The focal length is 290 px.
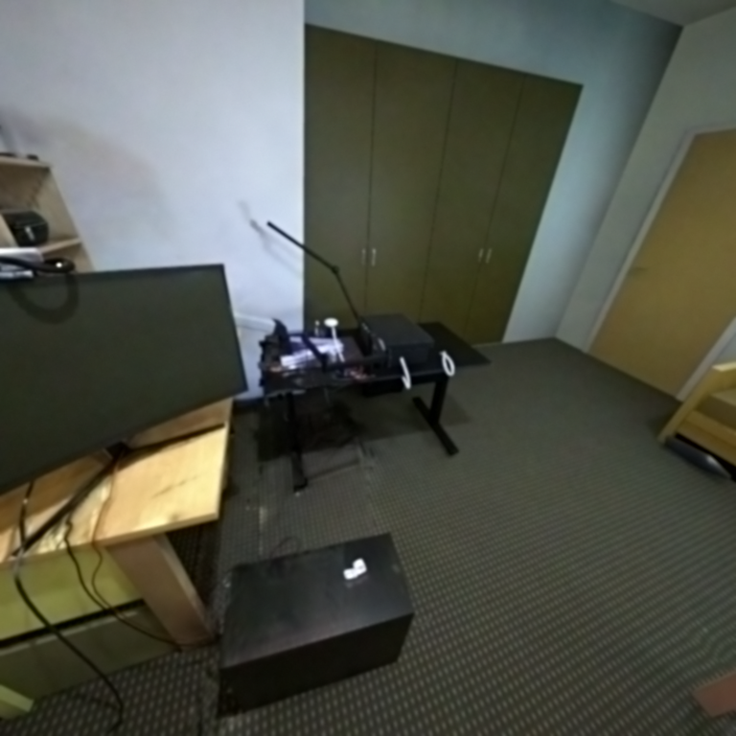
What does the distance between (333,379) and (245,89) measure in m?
1.56

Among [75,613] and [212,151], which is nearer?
[75,613]

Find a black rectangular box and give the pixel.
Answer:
(399,335)

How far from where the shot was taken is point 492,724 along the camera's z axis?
954mm

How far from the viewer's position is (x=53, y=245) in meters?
1.11

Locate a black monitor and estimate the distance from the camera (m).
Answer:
(165, 359), 0.776 m

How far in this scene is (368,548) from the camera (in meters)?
0.97

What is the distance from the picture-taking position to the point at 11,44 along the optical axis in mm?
1187

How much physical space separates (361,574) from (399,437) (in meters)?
1.21

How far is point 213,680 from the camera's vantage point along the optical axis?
39.71 inches

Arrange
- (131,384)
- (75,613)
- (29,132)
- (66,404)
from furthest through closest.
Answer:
(29,132) > (75,613) > (131,384) > (66,404)

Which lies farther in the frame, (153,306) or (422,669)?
(422,669)

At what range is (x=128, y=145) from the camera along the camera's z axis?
143.5cm

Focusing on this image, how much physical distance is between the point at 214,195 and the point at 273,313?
30.18 inches

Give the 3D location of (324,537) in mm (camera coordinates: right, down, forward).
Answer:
(-221, 856, 1449)

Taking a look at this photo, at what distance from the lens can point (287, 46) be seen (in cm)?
144.5

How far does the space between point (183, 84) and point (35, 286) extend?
1491mm

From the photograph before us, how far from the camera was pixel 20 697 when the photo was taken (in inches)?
35.84

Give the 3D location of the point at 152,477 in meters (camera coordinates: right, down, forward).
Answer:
(-0.608, 0.310, 0.809)
